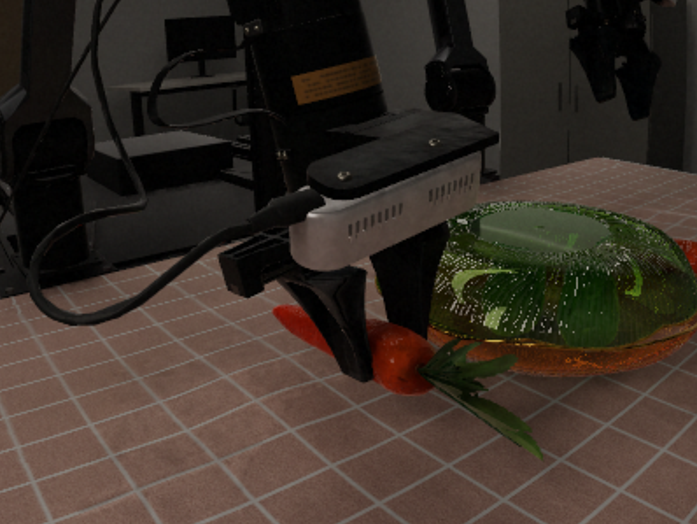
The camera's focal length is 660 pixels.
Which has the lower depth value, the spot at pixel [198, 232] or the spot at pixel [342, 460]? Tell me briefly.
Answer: Looks like the spot at pixel [342, 460].
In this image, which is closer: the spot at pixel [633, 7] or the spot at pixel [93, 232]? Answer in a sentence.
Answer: The spot at pixel [633, 7] is the nearer one.
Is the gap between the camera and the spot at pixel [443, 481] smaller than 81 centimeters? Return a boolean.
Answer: True
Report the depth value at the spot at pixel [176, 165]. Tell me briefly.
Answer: Close to 116.5 centimeters.
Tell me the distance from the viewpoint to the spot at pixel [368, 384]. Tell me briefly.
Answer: About 41.9 centimeters from the camera.
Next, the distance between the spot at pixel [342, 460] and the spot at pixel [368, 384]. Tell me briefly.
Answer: Best guess: 8.3 centimeters.
